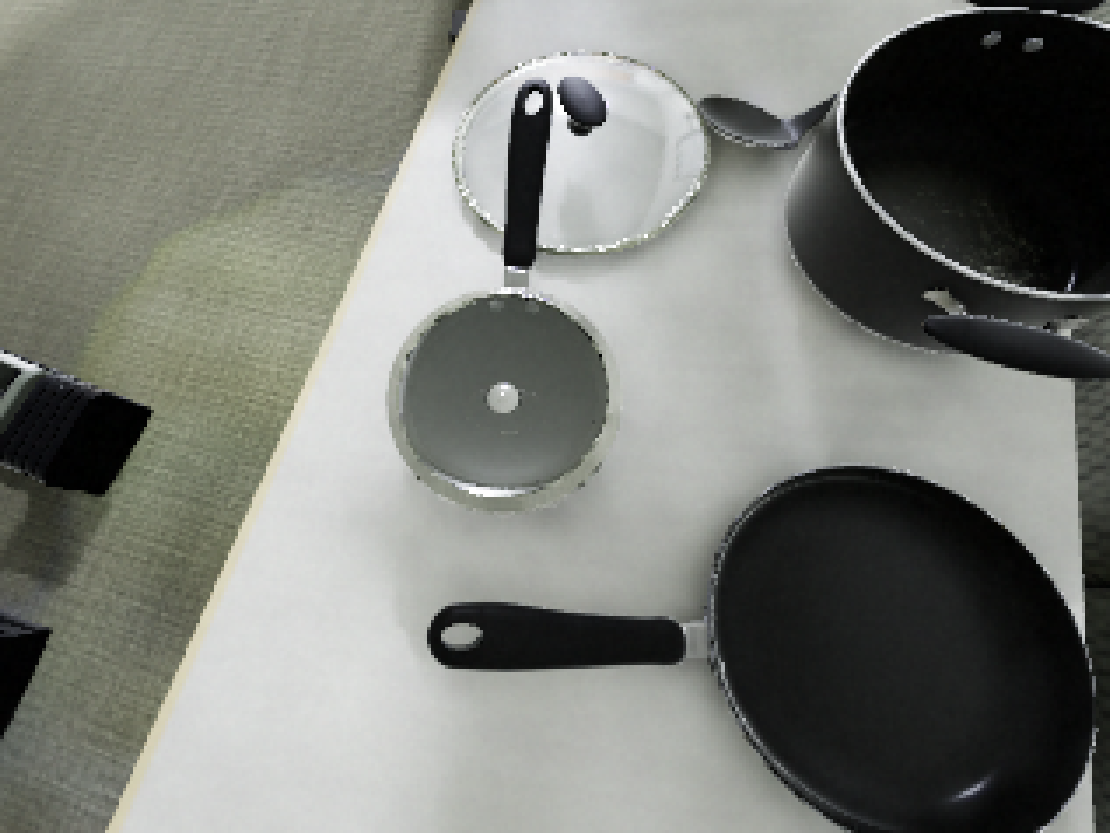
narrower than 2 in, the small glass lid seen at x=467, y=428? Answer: No
